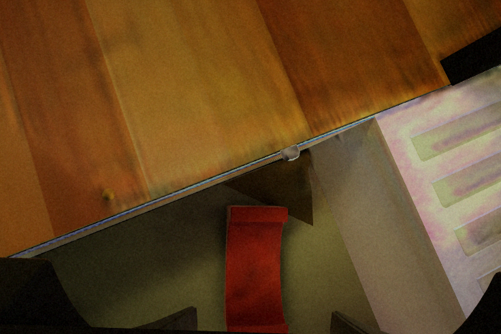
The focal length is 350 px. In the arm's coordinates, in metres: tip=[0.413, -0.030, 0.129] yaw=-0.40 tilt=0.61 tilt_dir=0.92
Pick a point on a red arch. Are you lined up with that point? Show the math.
Red arch: at (243, 312)
Spot straight below the gripper: (250, 293)
Error right in the image ≈ -0.005 m
Error up in the image ≈ -0.009 m
Image right, in the arm's axes = (cos(yaw), sin(yaw)) = (cos(-0.40), sin(-0.40)) = (0.921, -0.389)
Image up, in the arm's axes = (-sin(yaw), cos(yaw)) = (0.389, 0.921)
Move = error right × image right + error up × image up = -0.005 × (0.921, -0.389) + (-0.009) × (0.389, 0.921) = (-0.008, -0.006) m
Target = tip + move = (0.413, -0.030) + (-0.008, -0.006) = (0.405, -0.036) m
Distance to move = √((-0.008)² + (-0.006)²) = 0.010 m
Lined up (within 0.02 m)? 0.010 < 0.02, so yes
